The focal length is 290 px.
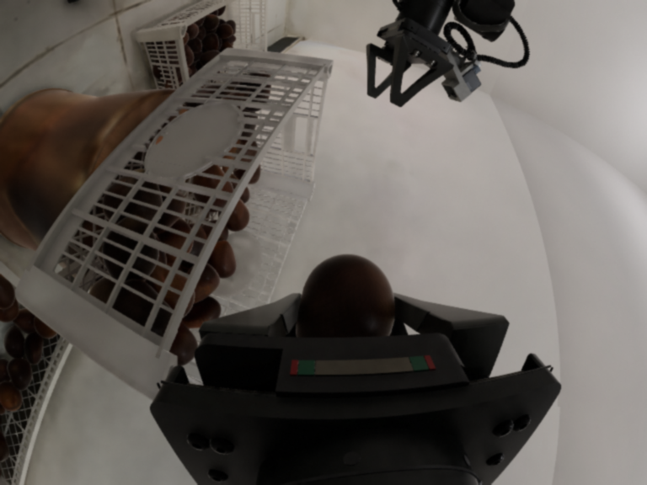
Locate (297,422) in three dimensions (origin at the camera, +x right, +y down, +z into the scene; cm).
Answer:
(-0.5, 3.5, 5.0)

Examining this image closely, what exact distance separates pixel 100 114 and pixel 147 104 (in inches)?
2.01

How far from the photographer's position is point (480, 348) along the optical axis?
7.7 centimetres

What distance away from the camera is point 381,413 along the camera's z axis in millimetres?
50

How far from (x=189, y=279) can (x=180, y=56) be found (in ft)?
1.773

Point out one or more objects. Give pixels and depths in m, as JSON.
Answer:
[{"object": "white crate", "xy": [42, 286], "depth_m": 0.134}]

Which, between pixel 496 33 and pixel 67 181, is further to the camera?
pixel 496 33

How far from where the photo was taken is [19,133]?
21.0 centimetres

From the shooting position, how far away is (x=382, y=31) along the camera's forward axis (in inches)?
12.33

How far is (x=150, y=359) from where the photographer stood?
125 millimetres

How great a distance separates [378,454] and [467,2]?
0.416 m

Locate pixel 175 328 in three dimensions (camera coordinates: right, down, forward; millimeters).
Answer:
(-82, 48, 142)

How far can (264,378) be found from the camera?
0.235ft

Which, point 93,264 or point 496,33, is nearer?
point 93,264

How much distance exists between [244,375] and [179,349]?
0.275 metres

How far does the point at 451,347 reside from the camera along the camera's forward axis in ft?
0.221

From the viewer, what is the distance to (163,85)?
58.6cm

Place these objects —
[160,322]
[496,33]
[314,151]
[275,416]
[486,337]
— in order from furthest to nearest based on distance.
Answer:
[314,151] → [496,33] → [160,322] → [486,337] → [275,416]
